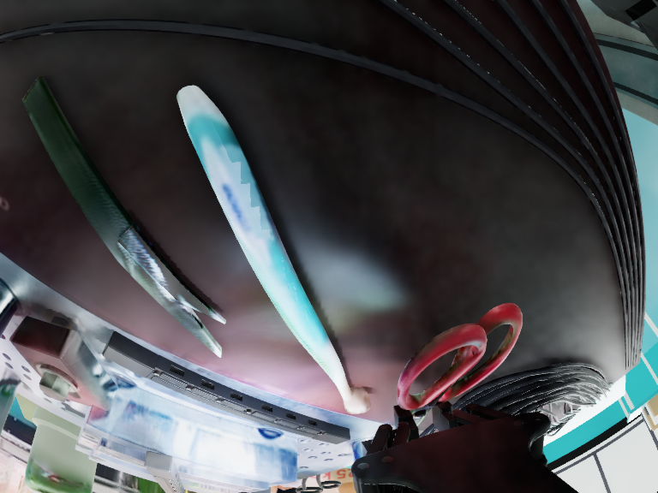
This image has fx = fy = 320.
the tweezers at (116,237) observed depth - 107 mm
camera range to the red scissors at (503,314) - 116 mm
camera distance the dark grey bar at (302,426) minus the black cable at (320,50) - 147 mm
distance from the black cable at (320,50) to the tweezers at (116,237) - 101 mm
camera-nearest of the point at (541,50) and the point at (444,438) - The point at (541,50)
deeper object, the point at (519,383) vs the point at (402,430) - The point at (519,383)
depth of the point at (523,103) - 86 mm
farther one between the point at (142,287) and the point at (521,430) - The point at (142,287)
